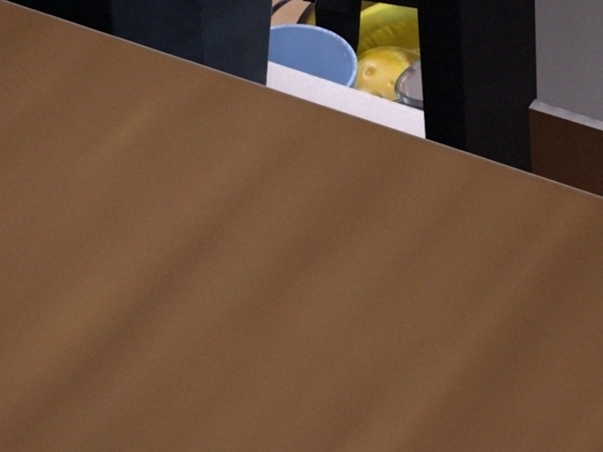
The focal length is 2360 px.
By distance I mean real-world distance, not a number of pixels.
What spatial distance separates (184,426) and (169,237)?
4.2cm

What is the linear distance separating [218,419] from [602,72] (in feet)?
0.858

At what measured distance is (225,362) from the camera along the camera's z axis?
353 millimetres

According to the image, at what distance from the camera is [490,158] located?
587 mm

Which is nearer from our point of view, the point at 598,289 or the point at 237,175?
the point at 598,289

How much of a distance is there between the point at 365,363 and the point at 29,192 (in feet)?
0.229

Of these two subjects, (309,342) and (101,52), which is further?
(101,52)

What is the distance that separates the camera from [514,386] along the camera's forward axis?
34.4 cm

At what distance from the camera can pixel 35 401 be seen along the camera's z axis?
1.147 feet

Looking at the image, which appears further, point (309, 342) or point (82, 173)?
point (82, 173)

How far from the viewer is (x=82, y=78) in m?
0.408

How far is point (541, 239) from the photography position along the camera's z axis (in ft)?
1.204

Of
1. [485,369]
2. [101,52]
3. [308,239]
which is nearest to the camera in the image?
[485,369]

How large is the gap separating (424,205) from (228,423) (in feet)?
0.179

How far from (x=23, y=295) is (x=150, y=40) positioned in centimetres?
23.0

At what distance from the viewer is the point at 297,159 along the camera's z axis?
1.268 ft

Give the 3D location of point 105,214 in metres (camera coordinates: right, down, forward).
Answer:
(-0.032, -0.002, 0.380)

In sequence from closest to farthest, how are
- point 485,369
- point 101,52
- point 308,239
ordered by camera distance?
point 485,369
point 308,239
point 101,52

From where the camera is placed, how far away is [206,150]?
0.390 m

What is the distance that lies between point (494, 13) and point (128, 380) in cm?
23.4

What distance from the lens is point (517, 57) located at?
58.2cm

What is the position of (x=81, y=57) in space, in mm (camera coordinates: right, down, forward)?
(-38, -29, 412)

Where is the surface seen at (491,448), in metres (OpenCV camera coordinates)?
(0.027, 0.032, 0.335)
